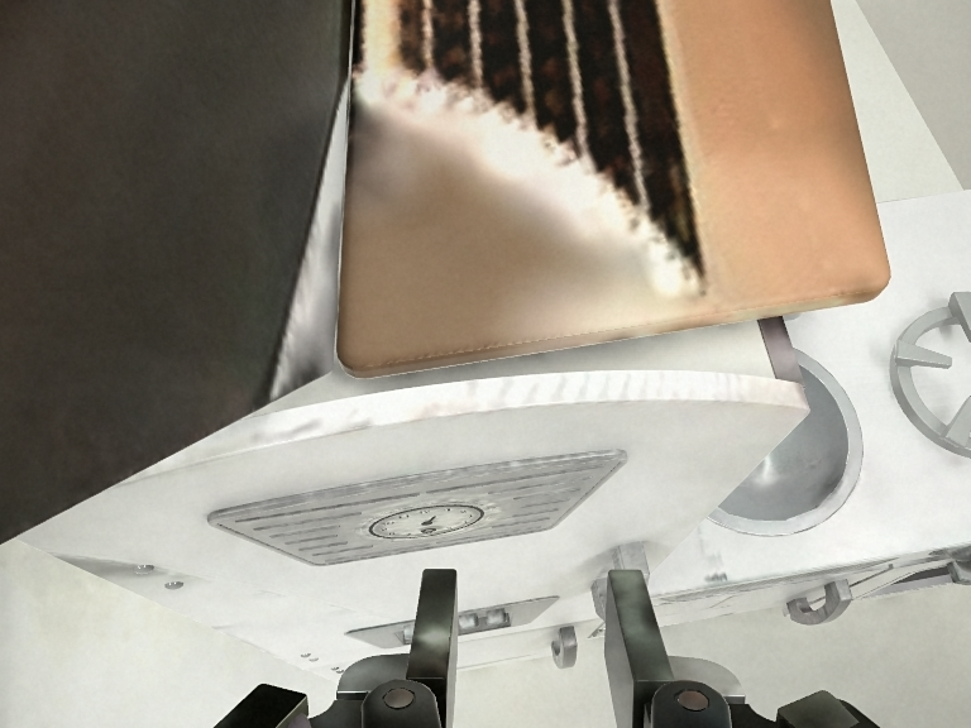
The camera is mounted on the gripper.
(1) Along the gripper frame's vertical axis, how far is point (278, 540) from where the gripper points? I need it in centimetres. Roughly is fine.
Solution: down: 4
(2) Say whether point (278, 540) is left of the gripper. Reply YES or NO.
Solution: YES.
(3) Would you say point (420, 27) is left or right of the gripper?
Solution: left
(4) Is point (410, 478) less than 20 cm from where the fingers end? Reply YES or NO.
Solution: YES.
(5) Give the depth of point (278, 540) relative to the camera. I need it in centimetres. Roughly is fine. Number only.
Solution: 30
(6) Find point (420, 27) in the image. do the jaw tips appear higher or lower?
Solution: Lower.
